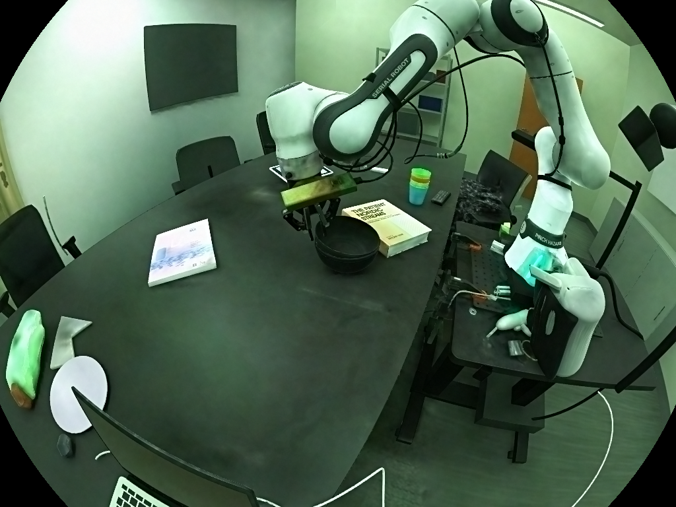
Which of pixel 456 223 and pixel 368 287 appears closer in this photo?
pixel 368 287

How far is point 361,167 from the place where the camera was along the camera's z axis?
1312mm

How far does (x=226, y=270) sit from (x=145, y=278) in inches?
10.81

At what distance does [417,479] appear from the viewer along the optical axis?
729 mm

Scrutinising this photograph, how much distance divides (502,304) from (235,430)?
0.639m

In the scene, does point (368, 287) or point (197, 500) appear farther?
point (368, 287)

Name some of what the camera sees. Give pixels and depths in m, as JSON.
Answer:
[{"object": "white angular slab", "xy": [64, 332], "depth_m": 0.395}, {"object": "laptop", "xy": [154, 462], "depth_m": 0.163}]

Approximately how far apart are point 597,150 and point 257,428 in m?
0.812

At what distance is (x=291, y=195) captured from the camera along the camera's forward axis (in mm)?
438

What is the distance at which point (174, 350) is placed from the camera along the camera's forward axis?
0.448 meters

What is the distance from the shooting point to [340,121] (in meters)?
0.326

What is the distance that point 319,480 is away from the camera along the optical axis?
0.283 m

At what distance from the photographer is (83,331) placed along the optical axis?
428 mm

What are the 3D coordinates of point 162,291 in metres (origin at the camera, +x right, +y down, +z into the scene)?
(-0.482, 0.104, 0.580)

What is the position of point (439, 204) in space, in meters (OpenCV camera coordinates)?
(0.431, -0.206, 1.014)

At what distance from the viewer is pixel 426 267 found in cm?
69.4

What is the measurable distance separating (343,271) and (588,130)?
0.668 meters

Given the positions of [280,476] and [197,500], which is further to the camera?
[280,476]
